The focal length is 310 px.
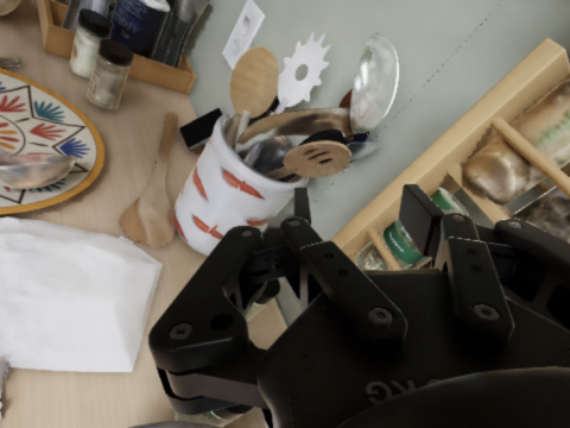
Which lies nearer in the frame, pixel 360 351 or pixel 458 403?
pixel 458 403

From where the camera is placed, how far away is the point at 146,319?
14.28 inches

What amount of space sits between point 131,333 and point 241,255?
0.29 m

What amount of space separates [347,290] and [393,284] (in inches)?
0.78

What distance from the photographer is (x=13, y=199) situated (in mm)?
355

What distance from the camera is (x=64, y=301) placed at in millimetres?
297

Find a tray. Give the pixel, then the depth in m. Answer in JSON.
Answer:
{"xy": [172, 77], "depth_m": 0.685}

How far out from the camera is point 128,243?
0.41 meters

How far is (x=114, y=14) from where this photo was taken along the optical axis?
0.59 m

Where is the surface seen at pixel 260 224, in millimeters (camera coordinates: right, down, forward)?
(-33, 14, 436)

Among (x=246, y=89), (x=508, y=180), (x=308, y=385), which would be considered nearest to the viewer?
(x=308, y=385)

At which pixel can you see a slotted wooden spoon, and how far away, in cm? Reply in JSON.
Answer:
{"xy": [293, 163], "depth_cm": 34.3}

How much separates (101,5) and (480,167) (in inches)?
25.90

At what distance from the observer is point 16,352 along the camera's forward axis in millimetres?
271

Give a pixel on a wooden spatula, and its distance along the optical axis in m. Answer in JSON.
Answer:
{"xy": [151, 220], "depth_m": 0.451}

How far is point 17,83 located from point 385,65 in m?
0.51

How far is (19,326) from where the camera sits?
10.87 inches

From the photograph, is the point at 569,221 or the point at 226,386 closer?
the point at 226,386

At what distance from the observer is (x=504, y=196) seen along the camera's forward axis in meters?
0.22

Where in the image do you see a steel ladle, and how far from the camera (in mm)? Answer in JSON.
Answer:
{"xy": [23, 167], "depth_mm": 322}

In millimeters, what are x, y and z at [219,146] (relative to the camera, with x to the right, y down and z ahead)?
(-77, -80, 370)
